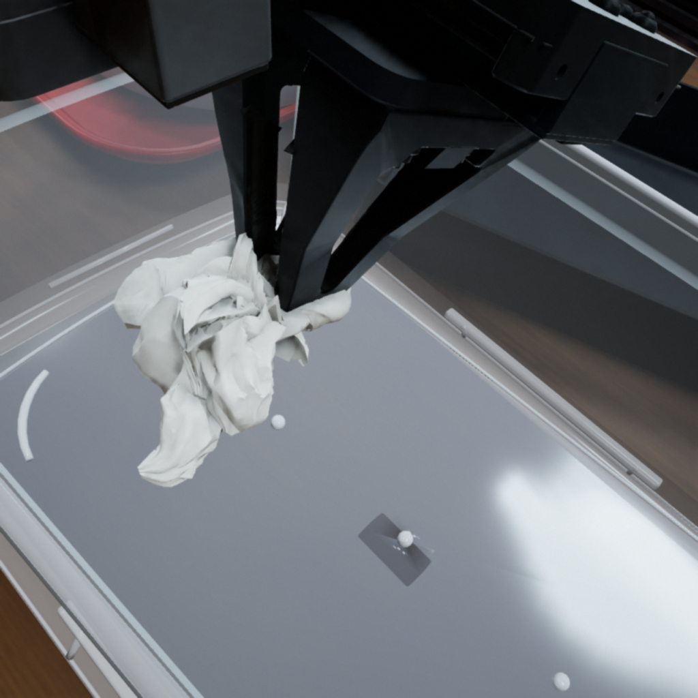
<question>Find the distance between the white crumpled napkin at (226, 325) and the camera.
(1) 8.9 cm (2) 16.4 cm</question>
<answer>2</answer>
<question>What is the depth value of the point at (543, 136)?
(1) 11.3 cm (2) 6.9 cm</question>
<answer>1</answer>
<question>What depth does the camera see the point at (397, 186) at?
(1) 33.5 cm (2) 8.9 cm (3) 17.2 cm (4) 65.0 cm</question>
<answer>3</answer>
